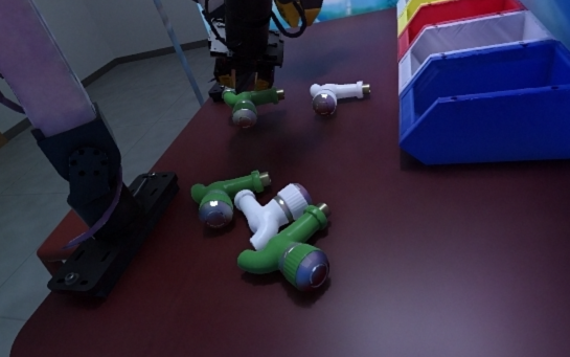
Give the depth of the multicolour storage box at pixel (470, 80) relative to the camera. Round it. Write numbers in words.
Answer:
seventeen inches
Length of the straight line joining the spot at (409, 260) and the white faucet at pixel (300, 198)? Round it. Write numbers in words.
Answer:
five inches
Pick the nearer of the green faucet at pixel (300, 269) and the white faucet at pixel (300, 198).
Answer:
the green faucet
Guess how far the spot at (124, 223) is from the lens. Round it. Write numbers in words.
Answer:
sixteen inches
